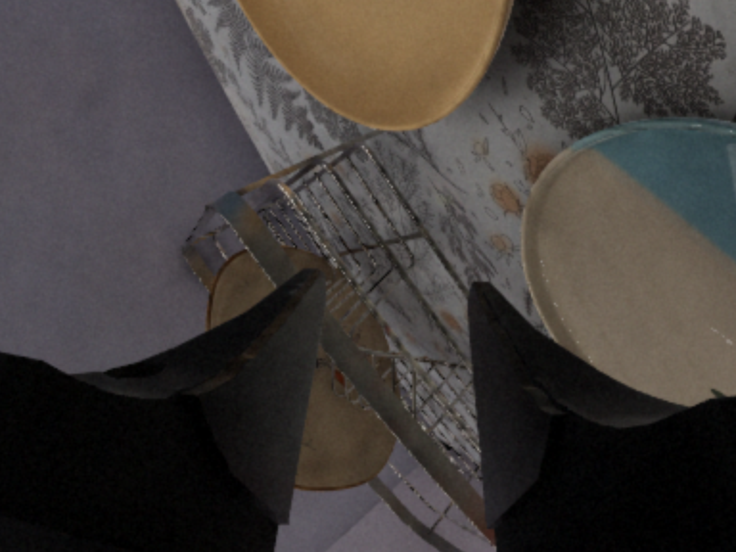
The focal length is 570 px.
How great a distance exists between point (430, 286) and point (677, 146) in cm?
26.7

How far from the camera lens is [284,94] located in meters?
0.41

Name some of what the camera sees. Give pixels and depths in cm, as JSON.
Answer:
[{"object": "metal wire dish rack", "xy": [414, 430], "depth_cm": 28.8}]

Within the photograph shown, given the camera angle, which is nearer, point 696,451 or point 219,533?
point 696,451

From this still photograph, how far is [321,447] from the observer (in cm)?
42.4

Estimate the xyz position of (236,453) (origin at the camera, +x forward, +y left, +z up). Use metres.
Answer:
(0.082, 0.020, -0.027)

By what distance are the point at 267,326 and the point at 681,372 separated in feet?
0.73

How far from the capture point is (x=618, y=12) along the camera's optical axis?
16.1cm

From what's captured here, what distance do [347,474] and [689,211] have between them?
0.32m

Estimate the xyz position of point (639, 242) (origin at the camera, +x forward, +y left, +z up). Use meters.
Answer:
(0.215, -0.111, 0.012)

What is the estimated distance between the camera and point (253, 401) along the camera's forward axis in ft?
0.30

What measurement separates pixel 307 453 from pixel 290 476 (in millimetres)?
302

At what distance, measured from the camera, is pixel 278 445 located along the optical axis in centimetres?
11.0

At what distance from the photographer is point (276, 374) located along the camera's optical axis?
105 millimetres

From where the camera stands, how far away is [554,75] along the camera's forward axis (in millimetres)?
202

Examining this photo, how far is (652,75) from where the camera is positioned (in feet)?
0.55

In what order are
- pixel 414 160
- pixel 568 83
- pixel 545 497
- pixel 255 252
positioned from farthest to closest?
pixel 414 160
pixel 255 252
pixel 568 83
pixel 545 497

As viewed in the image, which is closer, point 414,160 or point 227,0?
point 414,160
